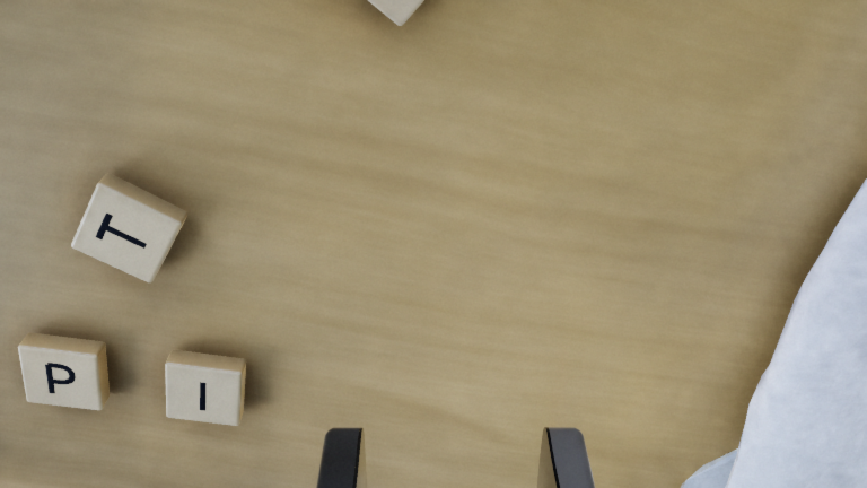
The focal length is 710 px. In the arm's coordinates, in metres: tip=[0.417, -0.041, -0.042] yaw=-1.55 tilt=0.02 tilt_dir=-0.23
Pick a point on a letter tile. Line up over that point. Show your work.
Letter tile: at (79, 375)
Going straight down, the gripper lands at: (447, 309)
Offset right in the picture ≈ -0.092 m
Offset up in the picture ≈ -0.015 m
Picture right, in the arm's axes = (cos(yaw), sin(yaw)) = (cos(-1.55), sin(-1.55)) = (0.021, -1.000)
Picture up, in the arm's axes = (-sin(yaw), cos(yaw)) = (1.000, 0.021)
Move = offset right × picture right + offset up × picture up = -0.092 × (0.021, -1.000) + (-0.015) × (1.000, 0.021) = (-0.017, 0.092) m
Target = tip + move = (0.417, -0.041) + (-0.017, 0.092) = (0.400, 0.051) m
Distance to move = √((-0.017)² + 0.092²) = 0.094 m
Already lined up (within 0.02 m)? 0.094 ≥ 0.02, so no
